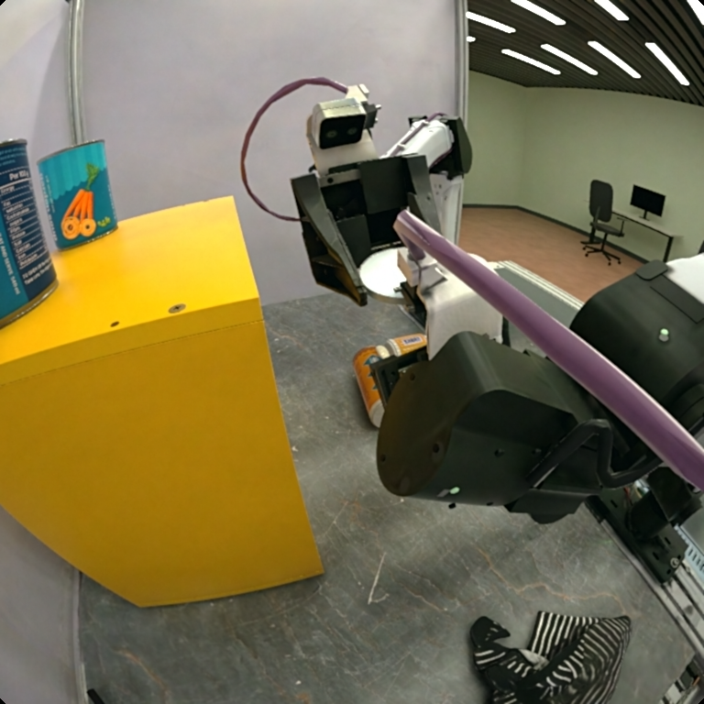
The depth of the blue can @ <64, 176> is 9.0 inches.
Pixel <174, 629> lies at roughly 10.4 inches from the camera.
The depth offset of pixel <420, 251> relative to pixel <618, 296> is 1.7 inches.
Of the two, pixel <451, 29> and pixel <183, 434>, the one nearest the camera is pixel <183, 434>.
Relative to pixel <458, 381>, the yellow cabinet @ <106, 467> is further back by 1.7 inches.
From the viewpoint of this photo, pixel <644, 333> is 4.2 inches away.
A string stretched from the yellow cabinet @ <106, 467> to the blue can @ <64, 176> would measure 11.8 inches.
